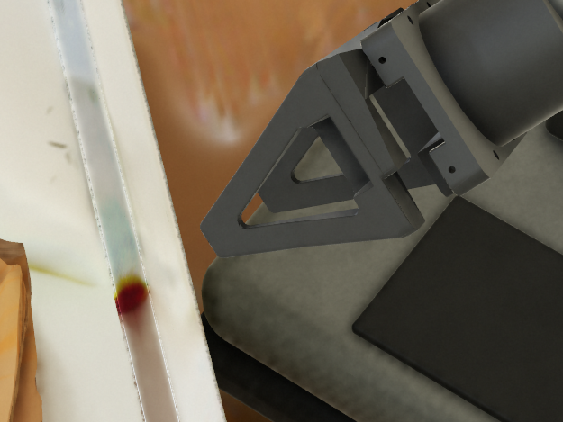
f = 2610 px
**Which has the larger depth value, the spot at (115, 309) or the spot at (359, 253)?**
the spot at (359, 253)

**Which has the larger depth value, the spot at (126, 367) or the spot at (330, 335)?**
the spot at (330, 335)

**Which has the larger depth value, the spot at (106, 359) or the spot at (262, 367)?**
the spot at (262, 367)

